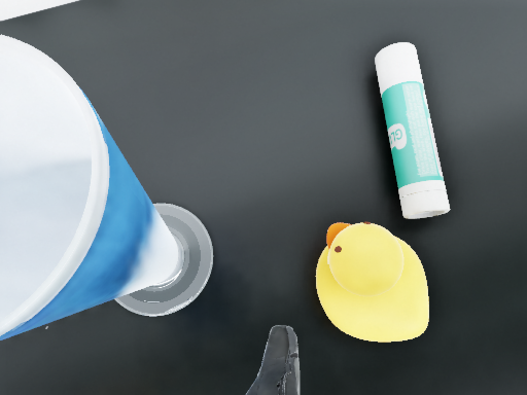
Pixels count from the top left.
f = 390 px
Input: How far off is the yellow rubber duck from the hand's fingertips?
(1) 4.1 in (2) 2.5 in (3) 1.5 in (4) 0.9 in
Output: 3
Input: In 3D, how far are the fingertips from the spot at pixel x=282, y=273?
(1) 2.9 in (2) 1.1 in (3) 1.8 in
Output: 1
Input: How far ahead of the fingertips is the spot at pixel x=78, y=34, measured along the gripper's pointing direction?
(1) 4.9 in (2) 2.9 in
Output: 1
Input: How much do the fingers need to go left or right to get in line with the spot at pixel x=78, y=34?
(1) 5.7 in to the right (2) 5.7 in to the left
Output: 2
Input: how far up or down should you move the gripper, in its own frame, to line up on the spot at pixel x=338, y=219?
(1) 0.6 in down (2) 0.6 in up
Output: 2
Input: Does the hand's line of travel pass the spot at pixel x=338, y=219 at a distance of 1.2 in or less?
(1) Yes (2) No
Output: 1
